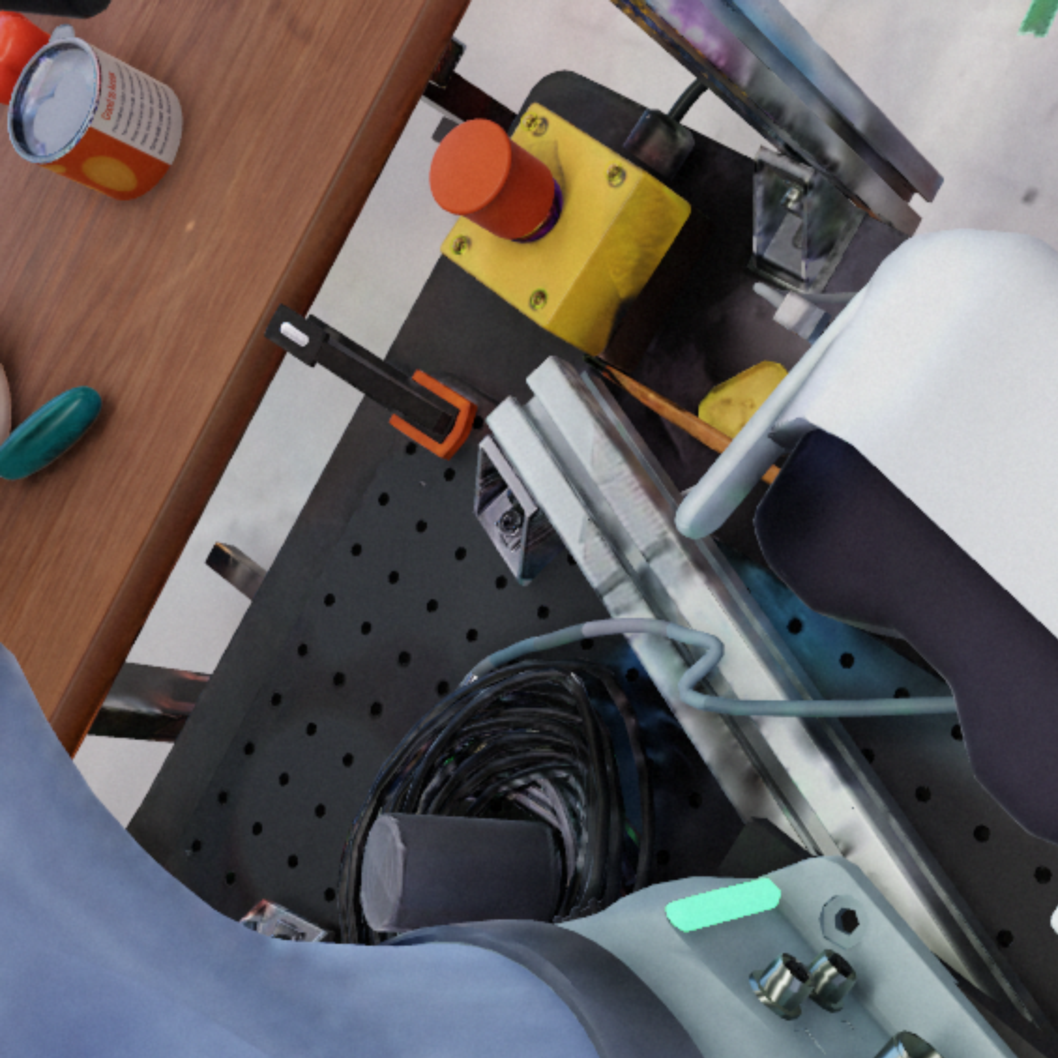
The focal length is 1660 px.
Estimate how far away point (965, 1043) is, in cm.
50.3
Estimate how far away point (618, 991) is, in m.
0.434
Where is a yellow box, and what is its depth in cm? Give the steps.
Position in the image: (572, 261)
Opposite edges: (436, 148), (674, 300)
Size in the image = √((674 − 436)² + (300 − 148)²) = 282 px
Actual size ≈ 11.5 cm
Depth = focal length × actual size / size in the image = 1660 × 11.5 / 282 = 67.7 cm
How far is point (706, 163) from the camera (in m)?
0.691
